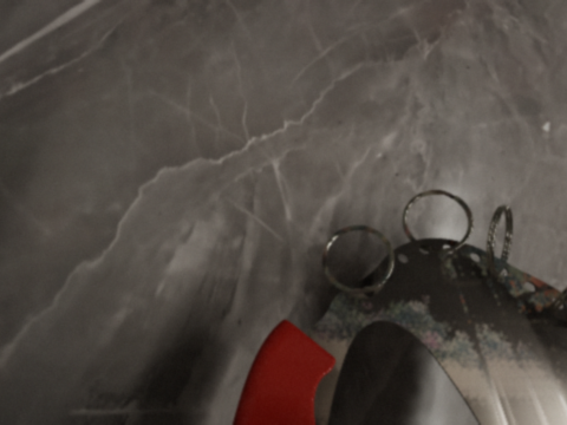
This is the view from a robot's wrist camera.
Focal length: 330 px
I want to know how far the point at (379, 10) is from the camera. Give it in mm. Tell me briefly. Maybe 180 millimetres.
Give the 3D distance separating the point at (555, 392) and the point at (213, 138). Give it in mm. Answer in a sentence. My estimate is 153 millimetres.
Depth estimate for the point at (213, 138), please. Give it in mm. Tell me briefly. Depth: 154 millimetres.
